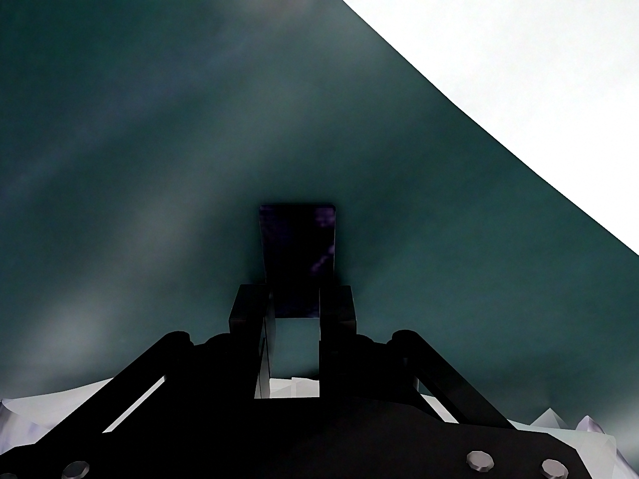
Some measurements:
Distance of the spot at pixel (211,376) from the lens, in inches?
4.2 in
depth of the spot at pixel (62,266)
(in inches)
5.5 in
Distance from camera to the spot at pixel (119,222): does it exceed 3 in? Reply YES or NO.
YES
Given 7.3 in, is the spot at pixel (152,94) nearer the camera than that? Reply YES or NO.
YES
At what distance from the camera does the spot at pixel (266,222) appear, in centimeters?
12.6 cm
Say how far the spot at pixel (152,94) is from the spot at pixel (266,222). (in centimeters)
3.8 cm
